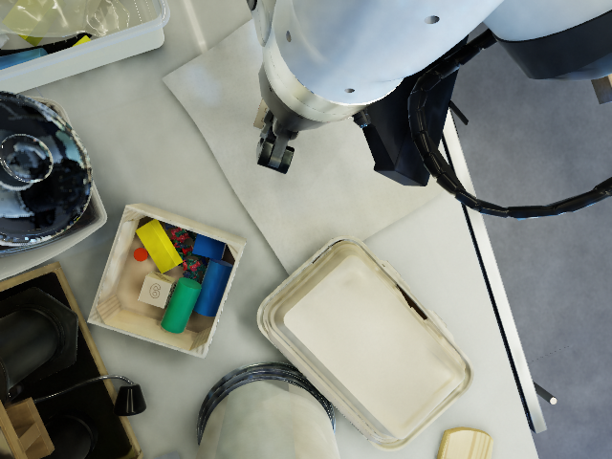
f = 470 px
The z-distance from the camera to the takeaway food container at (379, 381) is 51.0 cm.
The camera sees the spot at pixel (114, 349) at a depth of 55.8 cm.
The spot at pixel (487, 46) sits 33.6 cm from the camera.
